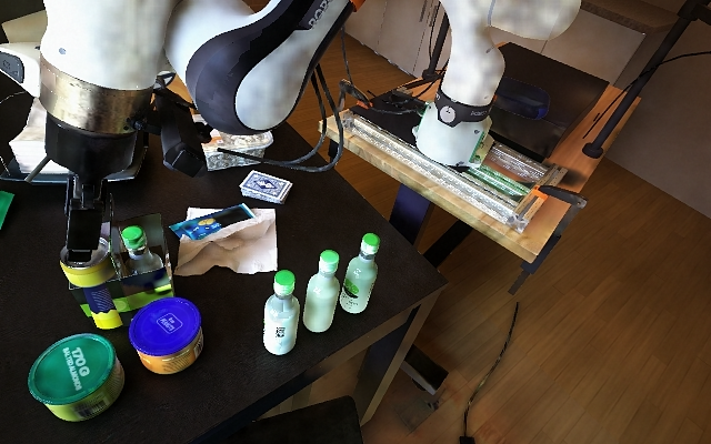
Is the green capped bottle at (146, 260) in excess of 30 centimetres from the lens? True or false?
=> true
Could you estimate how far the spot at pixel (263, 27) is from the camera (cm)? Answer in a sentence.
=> From where the picture was taken, the spot at pixel (263, 27) is about 30.7 centimetres away.
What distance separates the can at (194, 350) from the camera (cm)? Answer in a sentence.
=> The distance from the camera to the can at (194, 350) comes out to 54.2 centimetres.
